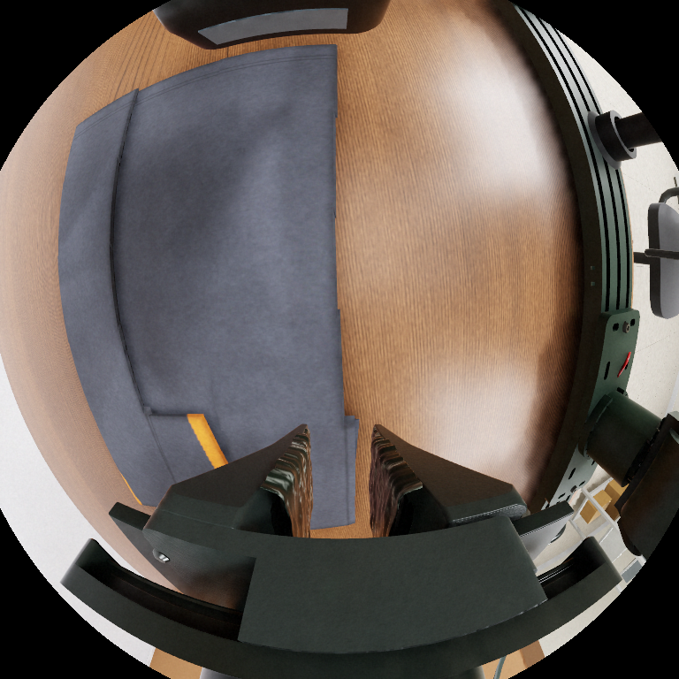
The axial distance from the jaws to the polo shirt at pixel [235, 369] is 4.5 cm.
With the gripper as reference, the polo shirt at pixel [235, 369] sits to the left.
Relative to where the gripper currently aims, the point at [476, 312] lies 8.9 cm right and 4.9 cm up.
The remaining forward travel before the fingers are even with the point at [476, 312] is 5.4 cm.
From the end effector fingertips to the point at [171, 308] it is 13.0 cm.
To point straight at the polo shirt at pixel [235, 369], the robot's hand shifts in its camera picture up.
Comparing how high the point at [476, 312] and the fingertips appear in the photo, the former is higher.
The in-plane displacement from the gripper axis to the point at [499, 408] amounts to 12.5 cm right and 2.6 cm down.
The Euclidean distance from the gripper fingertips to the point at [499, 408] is 13.9 cm.
